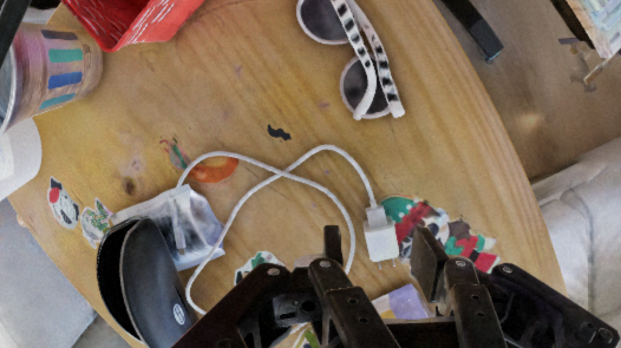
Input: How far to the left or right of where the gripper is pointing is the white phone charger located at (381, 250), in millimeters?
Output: right by 24 mm
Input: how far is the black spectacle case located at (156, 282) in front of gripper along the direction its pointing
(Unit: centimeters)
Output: roughly 7.3 cm
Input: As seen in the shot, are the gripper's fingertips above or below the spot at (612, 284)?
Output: above
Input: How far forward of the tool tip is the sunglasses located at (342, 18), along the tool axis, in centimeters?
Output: roughly 9.9 cm
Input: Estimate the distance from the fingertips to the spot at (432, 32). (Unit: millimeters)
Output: roughly 183 mm
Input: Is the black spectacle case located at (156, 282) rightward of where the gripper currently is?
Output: no
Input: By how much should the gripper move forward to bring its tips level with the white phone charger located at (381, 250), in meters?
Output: roughly 0.101 m
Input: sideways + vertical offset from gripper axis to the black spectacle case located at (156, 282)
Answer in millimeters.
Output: left by 166 mm, down by 70 mm
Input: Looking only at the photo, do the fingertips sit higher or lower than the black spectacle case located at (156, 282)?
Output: higher
